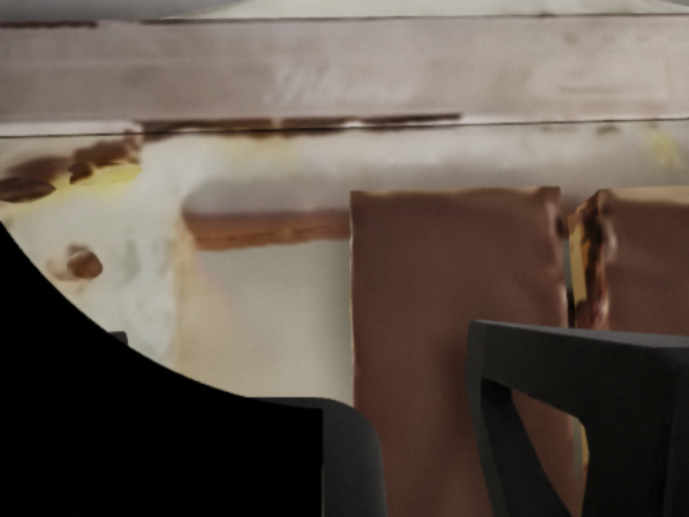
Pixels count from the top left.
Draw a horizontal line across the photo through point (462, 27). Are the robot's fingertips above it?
No.
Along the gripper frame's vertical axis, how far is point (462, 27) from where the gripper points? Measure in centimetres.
The TCP, moving up or down in the gripper's frame to center on point (462, 27), needs to go 6.7 centimetres up.
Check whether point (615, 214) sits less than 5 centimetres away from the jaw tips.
No
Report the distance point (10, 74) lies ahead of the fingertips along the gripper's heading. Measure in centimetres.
Point (10, 74): 7.8 centimetres.
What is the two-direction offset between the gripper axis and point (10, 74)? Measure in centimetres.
Move the gripper 8.9 centimetres to the left and 5.3 centimetres up.
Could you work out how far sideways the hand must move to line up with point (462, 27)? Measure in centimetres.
4.5 centimetres to the right or so.
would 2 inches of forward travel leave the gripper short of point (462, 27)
Yes
